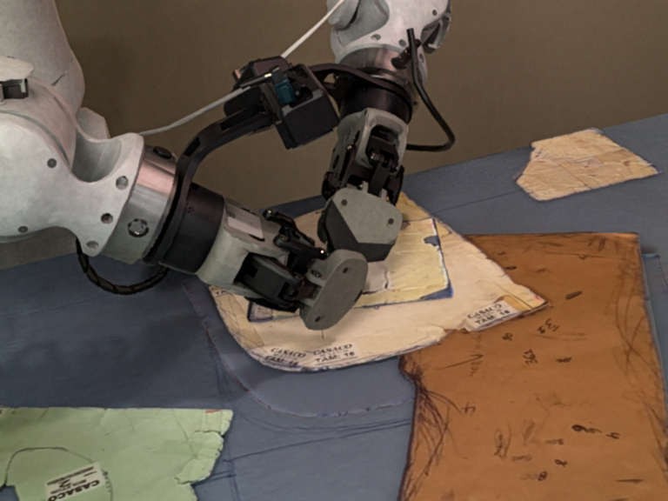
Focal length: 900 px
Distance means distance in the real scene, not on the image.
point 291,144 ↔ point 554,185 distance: 15 inches
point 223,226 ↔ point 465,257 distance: 10 inches
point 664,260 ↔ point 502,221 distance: 6 inches
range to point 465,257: 29 inches
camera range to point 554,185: 33 inches
